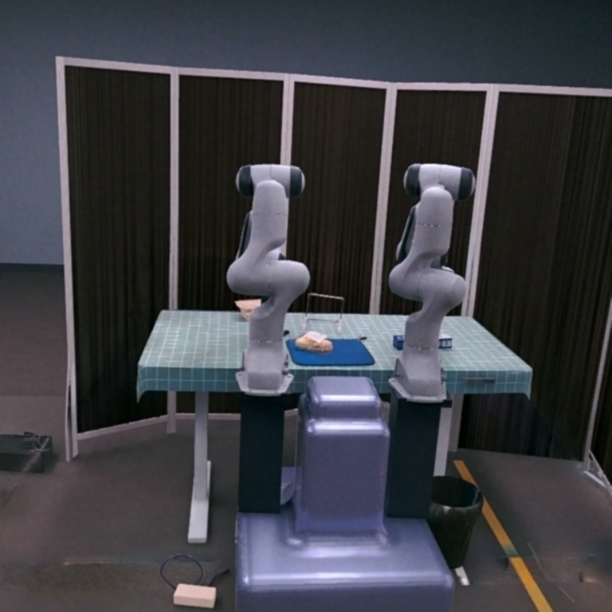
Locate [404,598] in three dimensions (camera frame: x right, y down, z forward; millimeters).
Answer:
(288, 855, 2039)

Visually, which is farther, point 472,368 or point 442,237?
point 472,368

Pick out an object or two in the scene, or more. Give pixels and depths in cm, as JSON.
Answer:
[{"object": "pale rectangular block", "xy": [184, 594], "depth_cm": 229.8}, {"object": "bread", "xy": [322, 340], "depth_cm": 257.3}, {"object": "blue towel", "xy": [355, 348], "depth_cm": 263.8}]

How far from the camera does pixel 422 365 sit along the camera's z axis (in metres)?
2.180

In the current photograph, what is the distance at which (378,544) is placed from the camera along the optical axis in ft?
7.110

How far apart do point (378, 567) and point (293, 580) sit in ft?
0.859

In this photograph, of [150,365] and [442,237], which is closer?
[442,237]

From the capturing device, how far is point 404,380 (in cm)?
220.3

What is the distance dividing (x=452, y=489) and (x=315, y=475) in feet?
2.611

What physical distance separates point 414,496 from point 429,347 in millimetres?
515

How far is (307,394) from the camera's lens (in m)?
2.229

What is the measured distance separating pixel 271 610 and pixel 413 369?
824mm

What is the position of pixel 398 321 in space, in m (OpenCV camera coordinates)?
(0.402, 0.068, 3.041)

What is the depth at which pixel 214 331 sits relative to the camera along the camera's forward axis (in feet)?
9.103

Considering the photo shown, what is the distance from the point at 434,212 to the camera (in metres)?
2.091

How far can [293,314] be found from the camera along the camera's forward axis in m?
3.060

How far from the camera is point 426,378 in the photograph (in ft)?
7.064
